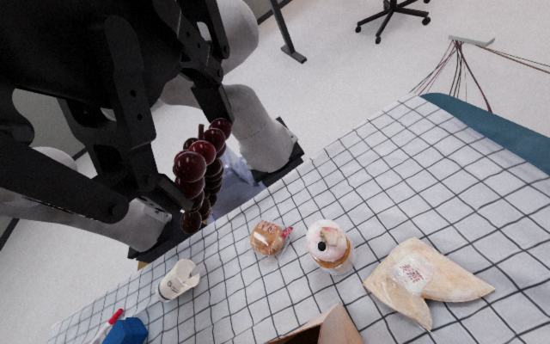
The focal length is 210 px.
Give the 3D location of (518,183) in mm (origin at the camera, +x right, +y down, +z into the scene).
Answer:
(423, 20, 358)

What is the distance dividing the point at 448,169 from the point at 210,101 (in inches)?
19.00

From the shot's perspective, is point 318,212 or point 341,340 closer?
point 341,340

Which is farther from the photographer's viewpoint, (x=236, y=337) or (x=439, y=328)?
(x=236, y=337)

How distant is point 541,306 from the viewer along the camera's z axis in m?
0.28

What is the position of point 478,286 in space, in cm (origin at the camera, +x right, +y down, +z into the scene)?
(30.4, 17.2, 30.8)

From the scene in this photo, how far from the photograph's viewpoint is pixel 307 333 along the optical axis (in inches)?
14.76

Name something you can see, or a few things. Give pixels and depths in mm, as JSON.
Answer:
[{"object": "yellowish snack bag", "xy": [389, 282], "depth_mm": 340}, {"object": "white paper cup", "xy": [186, 266], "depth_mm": 551}, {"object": "dark grapes", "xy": [192, 174], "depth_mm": 114}, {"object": "bread snack", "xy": [269, 235], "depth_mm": 460}, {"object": "pink dessert", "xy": [332, 237], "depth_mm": 335}]

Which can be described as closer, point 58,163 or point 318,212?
point 58,163

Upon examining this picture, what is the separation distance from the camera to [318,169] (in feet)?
1.84

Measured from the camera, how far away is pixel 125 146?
0.08 metres

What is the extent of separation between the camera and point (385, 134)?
20.84 inches

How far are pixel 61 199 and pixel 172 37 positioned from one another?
0.08 meters

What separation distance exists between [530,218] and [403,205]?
0.17 meters

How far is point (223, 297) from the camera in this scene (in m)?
0.48

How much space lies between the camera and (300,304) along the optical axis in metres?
0.41

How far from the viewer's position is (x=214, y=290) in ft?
1.65

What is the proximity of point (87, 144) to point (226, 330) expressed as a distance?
19.53 inches
